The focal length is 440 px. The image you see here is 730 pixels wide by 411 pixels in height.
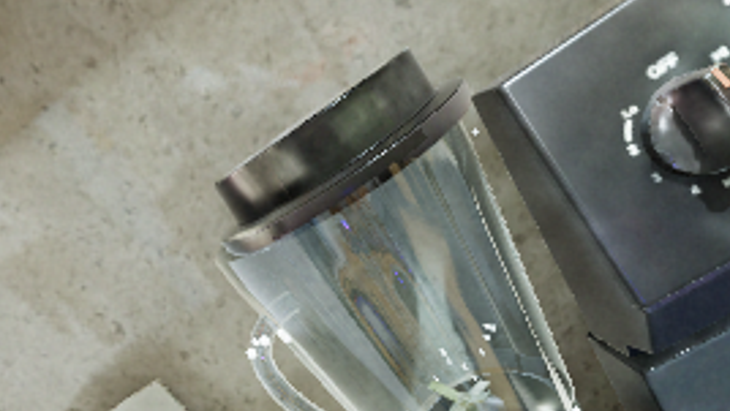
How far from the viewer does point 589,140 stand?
0.258m

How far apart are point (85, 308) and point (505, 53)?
382 mm

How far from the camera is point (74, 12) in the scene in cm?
30.0

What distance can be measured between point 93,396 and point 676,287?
1.392 feet

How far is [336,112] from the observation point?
0.606 ft

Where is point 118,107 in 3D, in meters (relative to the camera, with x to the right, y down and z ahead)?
(-0.185, -0.070, 0.313)

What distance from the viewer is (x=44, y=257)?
314 mm

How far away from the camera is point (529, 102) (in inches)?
10.17

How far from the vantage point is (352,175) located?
17.5cm

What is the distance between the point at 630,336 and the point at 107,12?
397 mm

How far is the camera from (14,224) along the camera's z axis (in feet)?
1.004

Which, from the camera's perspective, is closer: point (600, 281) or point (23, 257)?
point (600, 281)

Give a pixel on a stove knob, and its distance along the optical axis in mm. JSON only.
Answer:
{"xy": [720, 107], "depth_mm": 237}

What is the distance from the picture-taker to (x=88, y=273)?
322 mm

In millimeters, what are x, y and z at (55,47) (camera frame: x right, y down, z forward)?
(-222, -110, 300)

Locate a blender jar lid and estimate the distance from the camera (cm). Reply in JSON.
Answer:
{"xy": [379, 110], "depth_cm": 19.2}

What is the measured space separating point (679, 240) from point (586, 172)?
5.7 centimetres
